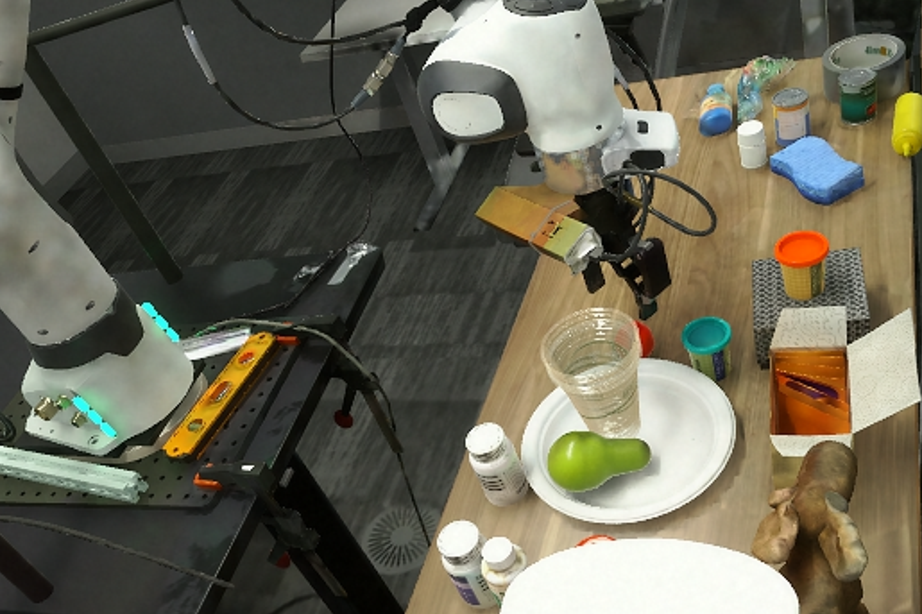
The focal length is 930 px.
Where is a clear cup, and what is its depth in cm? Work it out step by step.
Position in the image: (563, 353)
Opposite edges: (541, 343), (637, 343)
Size in the image = 637 − 541 = 96 px
Actual size ≈ 9.3 cm
Distance = focal length × actual size / size in the image = 930 × 9.3 / 96 = 90.1 cm
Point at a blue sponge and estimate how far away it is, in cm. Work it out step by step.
Position in the image: (813, 156)
Opposite edges: (800, 194), (832, 148)
Size in the image = √((832 − 800)² + (194 − 148)²) = 56 px
Actual size ≈ 7.4 cm
Distance = focal length × actual size / size in the image = 930 × 7.4 / 56 = 122.9 cm
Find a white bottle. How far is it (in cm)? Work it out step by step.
Position in the image: (509, 473)
Opposite edges: (479, 484), (521, 465)
Size in the image = √((521 − 479)² + (484 − 465)²) = 46 px
Actual size ≈ 4.6 cm
Distance = focal length × actual size / size in the image = 930 × 4.6 / 46 = 93.0 cm
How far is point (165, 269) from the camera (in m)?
1.379
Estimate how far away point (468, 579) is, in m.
0.841
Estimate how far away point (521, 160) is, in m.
2.537
